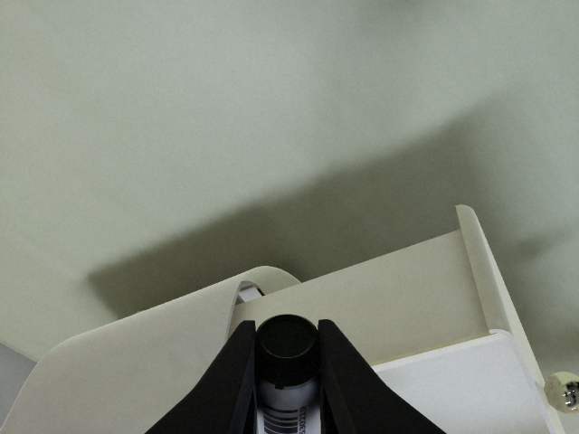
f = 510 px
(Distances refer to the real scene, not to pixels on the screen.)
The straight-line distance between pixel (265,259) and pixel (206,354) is 13.1 cm.
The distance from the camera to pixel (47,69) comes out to 30.6 cm.
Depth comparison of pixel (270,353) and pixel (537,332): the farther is pixel (537,332).
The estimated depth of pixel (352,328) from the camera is 23.6 cm.
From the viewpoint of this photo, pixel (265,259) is 38.5 cm away.
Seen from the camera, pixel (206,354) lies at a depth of 26.2 cm.
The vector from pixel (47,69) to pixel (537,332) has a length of 40.5 cm.
